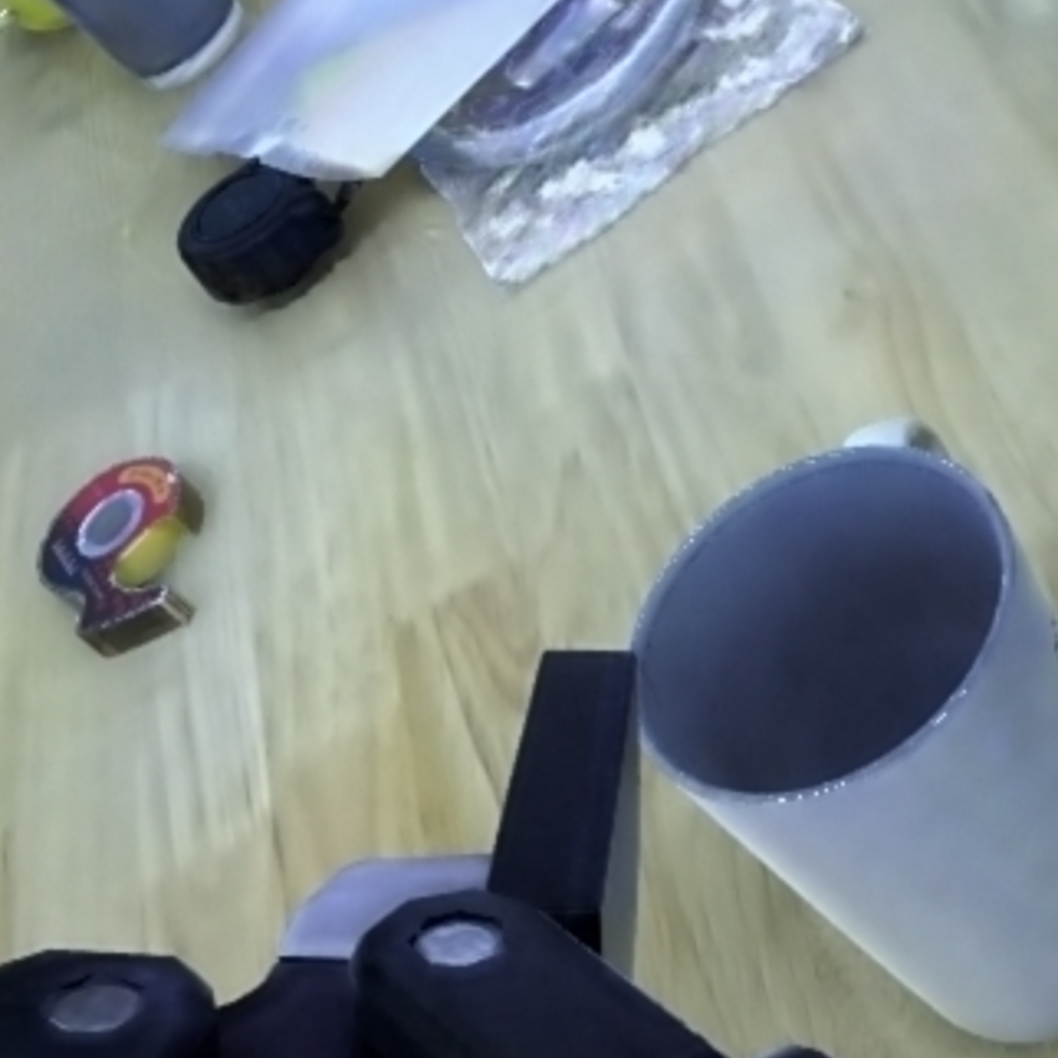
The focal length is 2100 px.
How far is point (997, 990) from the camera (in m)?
0.452
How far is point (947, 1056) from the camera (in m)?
0.487
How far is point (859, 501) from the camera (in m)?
0.443
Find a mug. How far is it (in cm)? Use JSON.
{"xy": [777, 645], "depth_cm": 46.2}
